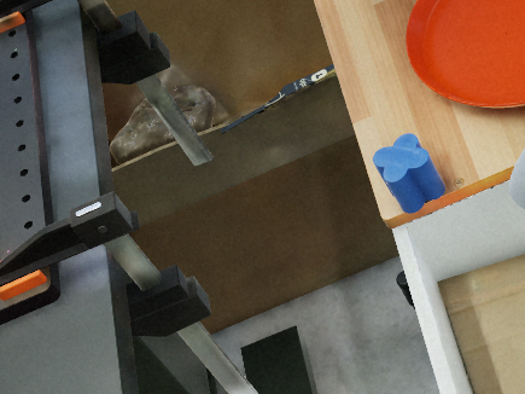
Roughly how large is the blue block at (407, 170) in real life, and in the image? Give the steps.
Physical span ≈ 4.7 cm
Opposite edges: (392, 145), (426, 200)
Apparent span = √((426 − 392)² + (200 − 145)²) = 65 px
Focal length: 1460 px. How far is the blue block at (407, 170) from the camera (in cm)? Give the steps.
Distance from the camera = focal length × physical span ÷ apparent span = 1460 × 4.7 ÷ 65 = 105.6 cm
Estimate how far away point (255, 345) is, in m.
1.768
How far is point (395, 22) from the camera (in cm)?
118.3
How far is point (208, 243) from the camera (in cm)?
171.1
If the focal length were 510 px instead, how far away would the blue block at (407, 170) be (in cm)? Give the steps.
Distance from the camera = focal length × physical span ÷ apparent span = 510 × 4.7 ÷ 65 = 36.9 cm
